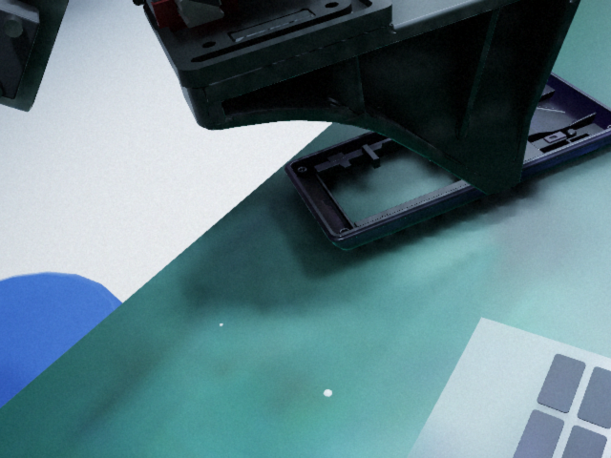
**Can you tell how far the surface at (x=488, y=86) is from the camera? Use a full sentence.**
Along the camera's viewing axis, the surface at (x=488, y=86) is 0.189 m out.

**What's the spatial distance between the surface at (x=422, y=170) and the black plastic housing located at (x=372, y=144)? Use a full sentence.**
The distance of the surface at (x=422, y=170) from the black plastic housing located at (x=372, y=144) is about 0.024 m.

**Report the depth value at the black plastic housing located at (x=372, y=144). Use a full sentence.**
In this image, the depth of the black plastic housing located at (x=372, y=144) is roughly 0.273 m.

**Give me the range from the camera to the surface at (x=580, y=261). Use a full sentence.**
Relative to the camera, the surface at (x=580, y=261) sits at a depth of 0.215 m.

